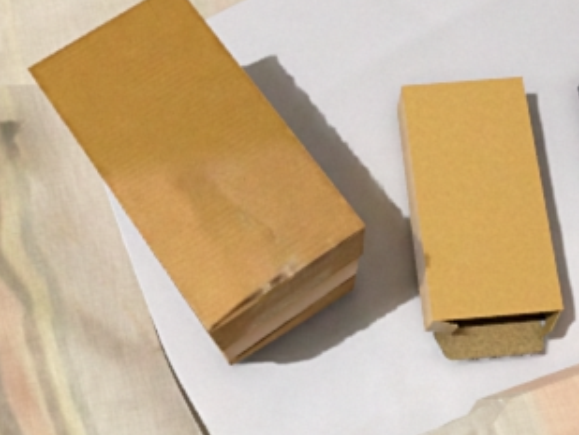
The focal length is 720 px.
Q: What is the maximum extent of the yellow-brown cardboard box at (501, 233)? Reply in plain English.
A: Roughly 22.6cm.
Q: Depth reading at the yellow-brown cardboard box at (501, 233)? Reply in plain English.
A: Looks like 56.3cm.
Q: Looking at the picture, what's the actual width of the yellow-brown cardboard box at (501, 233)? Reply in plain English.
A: It measures about 10.4cm.
